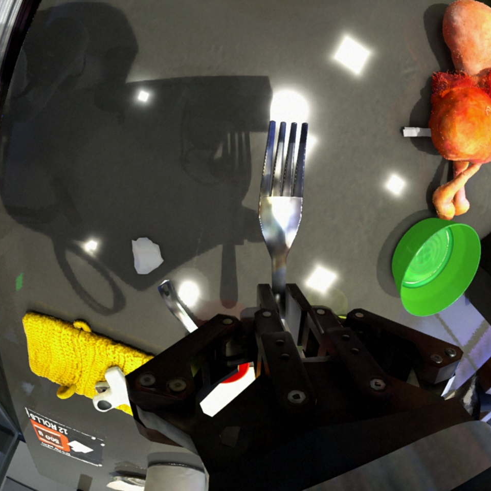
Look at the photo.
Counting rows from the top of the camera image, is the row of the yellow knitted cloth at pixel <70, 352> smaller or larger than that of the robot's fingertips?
larger
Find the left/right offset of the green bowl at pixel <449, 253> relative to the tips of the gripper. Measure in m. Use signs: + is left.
-0.254
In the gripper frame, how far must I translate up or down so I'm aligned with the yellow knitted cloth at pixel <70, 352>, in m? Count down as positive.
+0.162
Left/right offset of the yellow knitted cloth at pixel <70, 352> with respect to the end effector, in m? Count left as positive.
+0.252
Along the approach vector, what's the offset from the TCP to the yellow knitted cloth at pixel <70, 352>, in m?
0.139
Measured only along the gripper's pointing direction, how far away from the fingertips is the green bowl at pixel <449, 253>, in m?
0.107
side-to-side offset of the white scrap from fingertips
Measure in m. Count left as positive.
+0.112
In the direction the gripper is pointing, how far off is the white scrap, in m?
0.123
